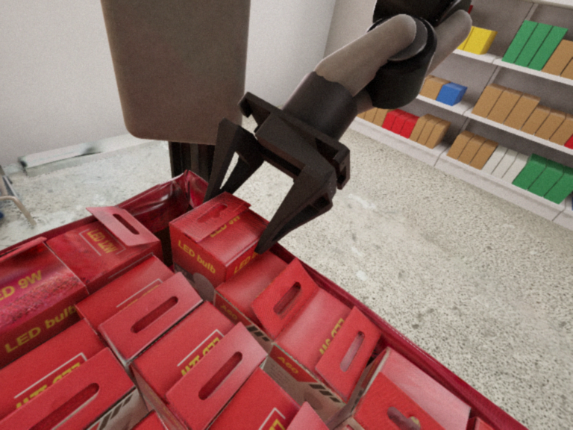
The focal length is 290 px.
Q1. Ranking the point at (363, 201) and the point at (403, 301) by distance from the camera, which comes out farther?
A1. The point at (363, 201).

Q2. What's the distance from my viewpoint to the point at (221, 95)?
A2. 0.39 m.

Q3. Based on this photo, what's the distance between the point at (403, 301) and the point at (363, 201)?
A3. 0.84 m.

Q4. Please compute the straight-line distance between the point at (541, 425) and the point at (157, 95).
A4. 1.68 m.

